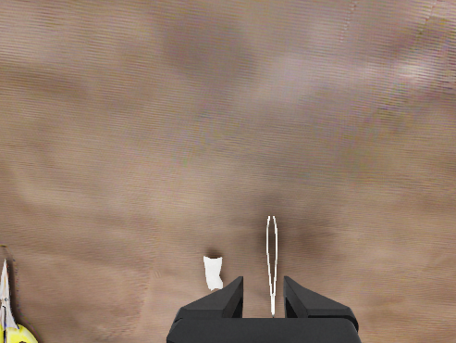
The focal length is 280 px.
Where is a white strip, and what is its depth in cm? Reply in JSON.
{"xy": [213, 267], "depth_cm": 20.8}
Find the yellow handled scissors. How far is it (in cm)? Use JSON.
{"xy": [6, 317], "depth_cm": 21.9}
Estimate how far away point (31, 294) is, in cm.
21.9
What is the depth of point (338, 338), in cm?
9.9
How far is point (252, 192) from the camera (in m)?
0.200
